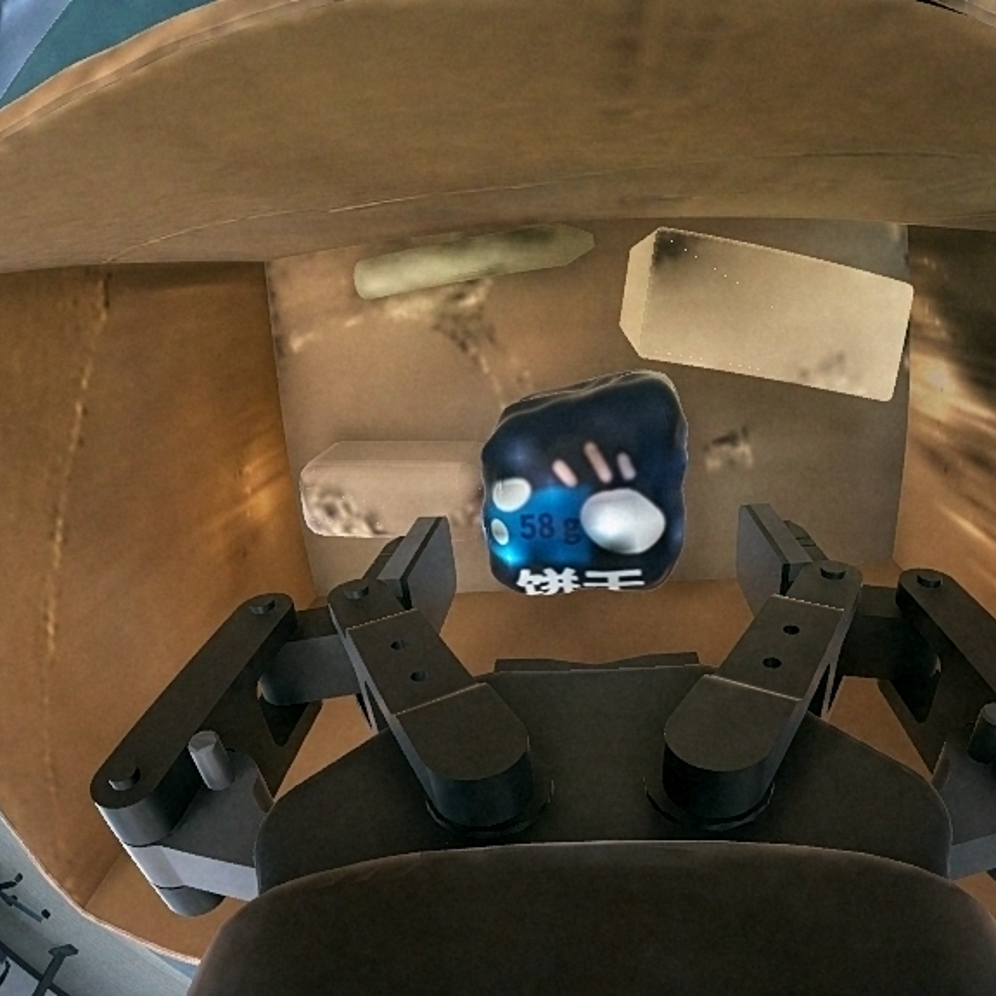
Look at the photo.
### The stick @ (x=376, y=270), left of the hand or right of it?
left

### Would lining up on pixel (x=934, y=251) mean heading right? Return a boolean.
true

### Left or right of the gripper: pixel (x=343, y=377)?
left

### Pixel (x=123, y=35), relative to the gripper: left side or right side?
left

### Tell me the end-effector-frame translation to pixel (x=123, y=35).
left: 19 centimetres, up: 19 centimetres, forward: 5 centimetres

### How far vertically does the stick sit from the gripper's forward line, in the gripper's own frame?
up: 7 centimetres

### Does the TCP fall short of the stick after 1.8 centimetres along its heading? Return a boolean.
true

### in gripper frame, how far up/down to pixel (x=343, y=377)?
up: 4 centimetres

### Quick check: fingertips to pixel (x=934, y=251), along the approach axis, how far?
3 centimetres

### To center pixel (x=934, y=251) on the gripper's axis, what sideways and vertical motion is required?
right: 11 centimetres, up: 8 centimetres

